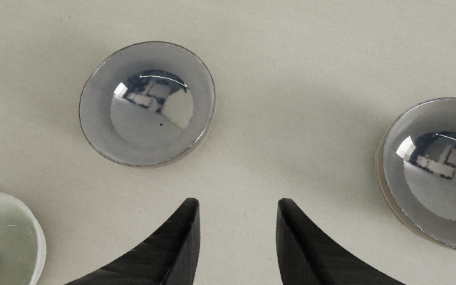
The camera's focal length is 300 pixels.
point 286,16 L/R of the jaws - Right.
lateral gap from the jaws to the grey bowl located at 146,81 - Left: 110mm.
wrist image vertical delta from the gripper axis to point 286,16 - Up: 95mm.
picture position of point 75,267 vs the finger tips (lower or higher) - Lower.
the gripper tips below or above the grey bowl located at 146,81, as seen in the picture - Below.
